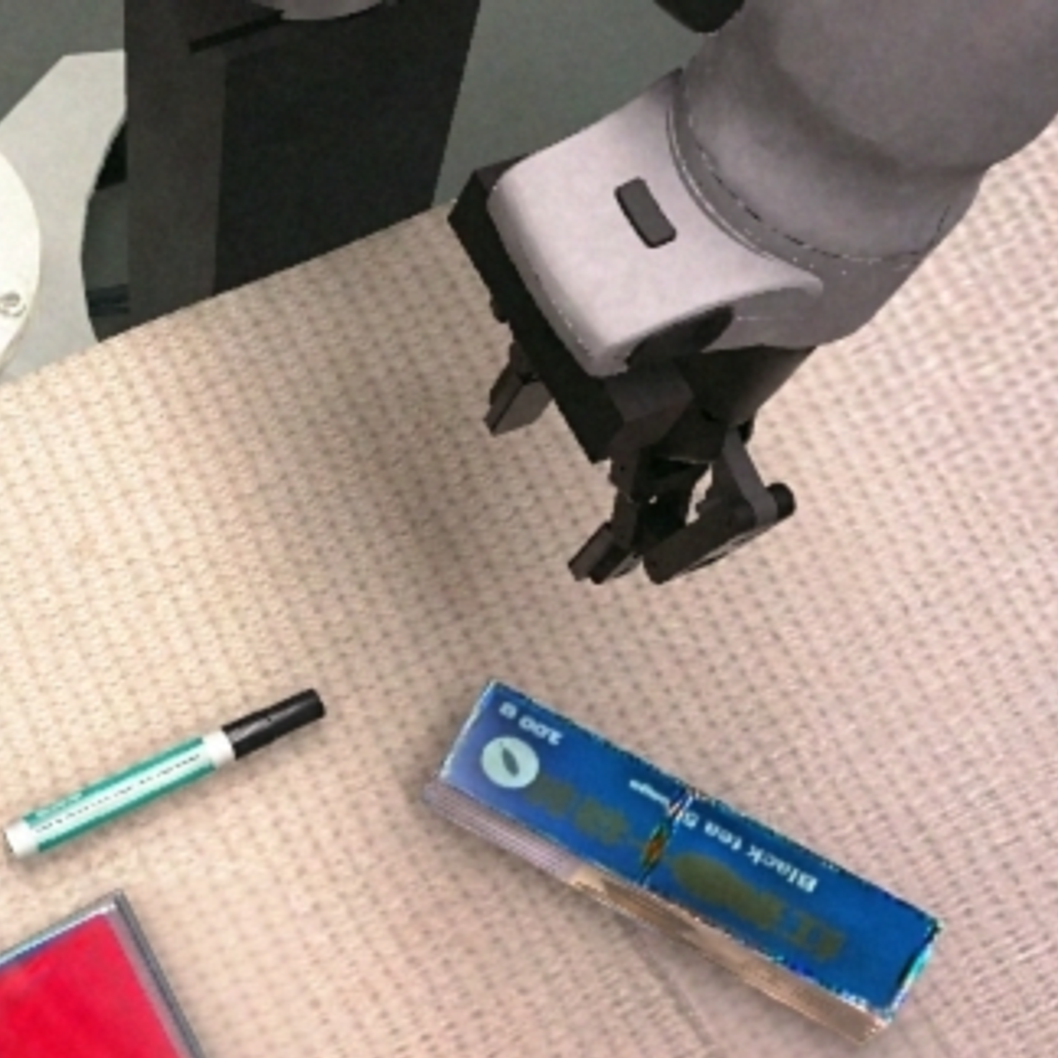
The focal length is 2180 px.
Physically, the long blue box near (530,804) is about 20.6 centimeters in length.
